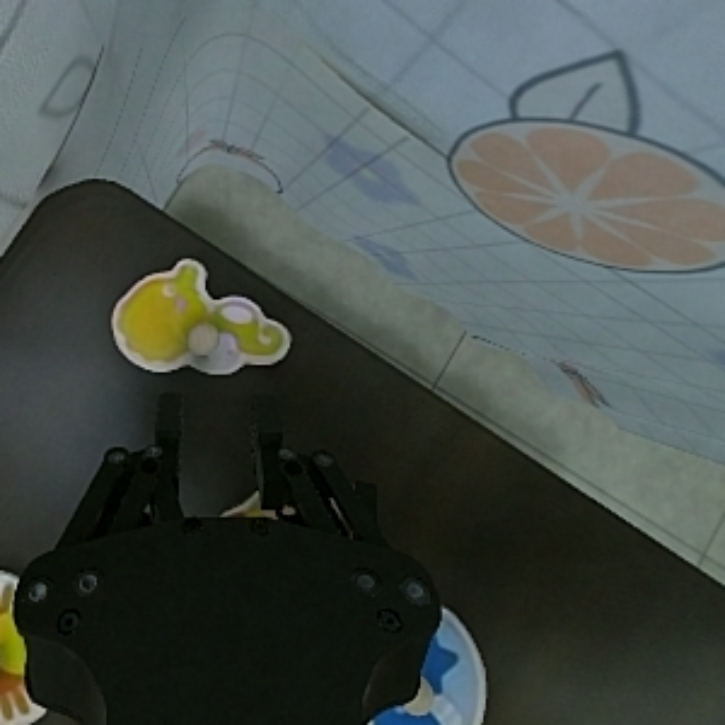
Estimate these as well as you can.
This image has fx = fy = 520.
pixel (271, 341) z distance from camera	21 centimeters
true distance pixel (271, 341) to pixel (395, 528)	9 centimeters
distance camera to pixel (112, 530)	12 centimeters
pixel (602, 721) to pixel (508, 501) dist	10 centimeters
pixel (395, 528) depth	24 centimeters
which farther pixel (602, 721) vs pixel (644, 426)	pixel (644, 426)
